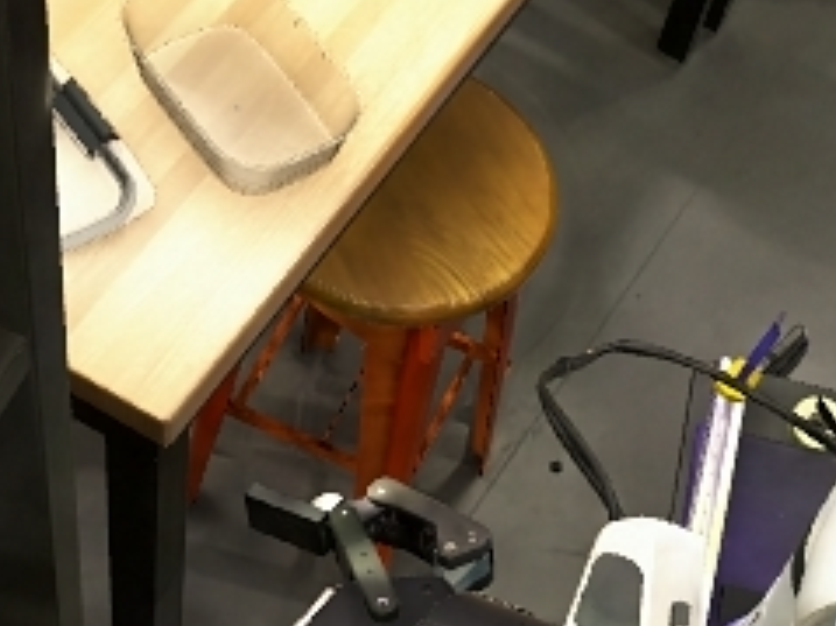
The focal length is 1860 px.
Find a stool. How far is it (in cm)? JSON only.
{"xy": [491, 183], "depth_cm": 191.9}
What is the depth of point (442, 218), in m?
1.884
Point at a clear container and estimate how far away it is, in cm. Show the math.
Position in the image: (190, 36)
Edges: (175, 122), (304, 19)
Size in pixels = √((304 - 175)² + (122 - 19)²) = 165 px
Real size ≈ 13.5 cm
Depth = focal length × real size / size in pixels = 1860 × 13.5 / 165 = 152.2 cm
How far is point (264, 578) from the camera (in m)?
2.351
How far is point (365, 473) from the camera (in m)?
2.102
